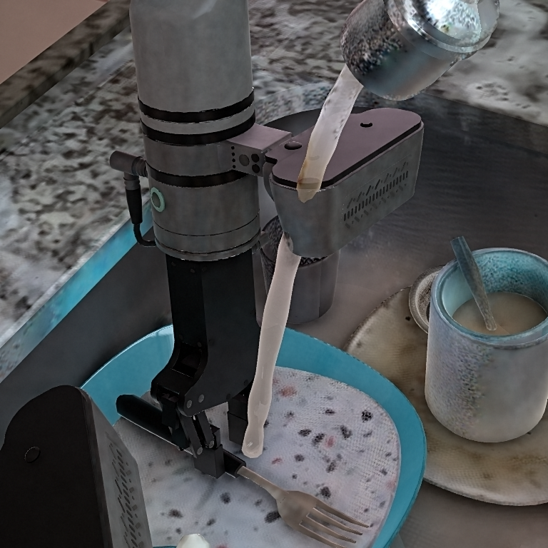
[request] how far is the spot at (100, 532) from the spoon at pixel (459, 245) in real life
A rough figure will do.
[reply] 16 inches
[request] Need depth of the black handled fork at pixel (287, 504) from the camera. A rough figure will do.
[reply] 26 inches
[request] Any idea how far the mug at pixel (467, 381) is from the spot at (161, 490)? A rough figure will do.
[reply] 8 inches
